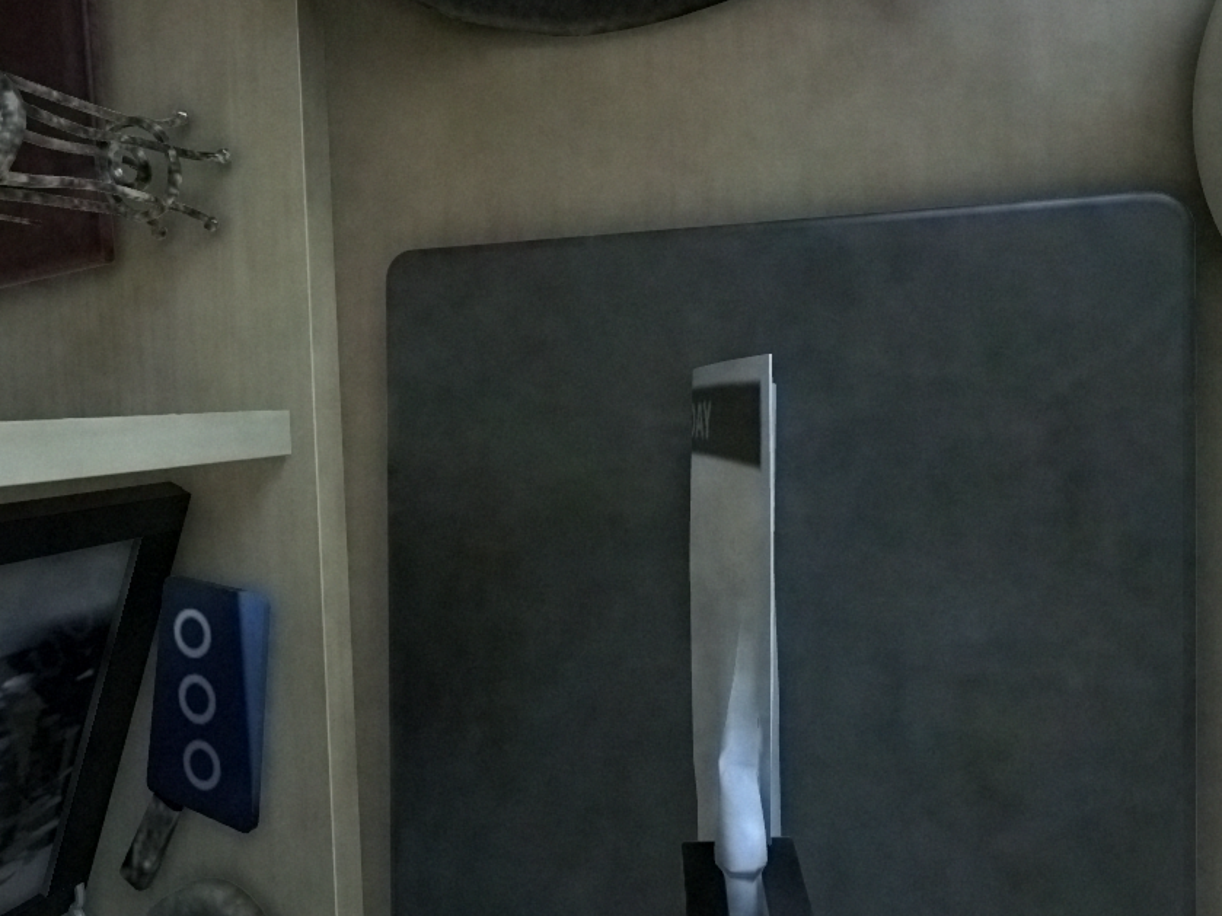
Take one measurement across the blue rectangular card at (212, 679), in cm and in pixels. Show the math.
Real size ≈ 9.4 cm
Opposite edges: (201, 813), (220, 584)
Apparent size = √((220 - 201)² + (813 - 584)²) = 230 px
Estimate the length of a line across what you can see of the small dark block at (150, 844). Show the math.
Real size ≈ 4.0 cm
Opposite edges: (132, 886), (170, 801)
Apparent size = √((170 - 132)² + (886 - 801)²) = 93 px
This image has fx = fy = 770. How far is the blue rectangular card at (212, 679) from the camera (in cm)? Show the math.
Depth = focal length × real size / apparent size = 770 × 9.4 / 230 = 31.5 cm
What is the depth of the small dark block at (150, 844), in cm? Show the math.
Depth = focal length × real size / apparent size = 770 × 4.0 / 93 = 33.1 cm
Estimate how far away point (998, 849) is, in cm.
20.8
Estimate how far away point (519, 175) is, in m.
0.28
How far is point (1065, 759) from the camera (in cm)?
20.2
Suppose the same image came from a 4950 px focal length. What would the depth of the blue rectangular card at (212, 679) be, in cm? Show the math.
Depth = focal length × real size / apparent size = 4950 × 9.4 / 230 = 202.3 cm
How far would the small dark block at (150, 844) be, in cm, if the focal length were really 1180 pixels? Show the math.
Depth = focal length × real size / apparent size = 1180 × 4.0 / 93 = 50.8 cm
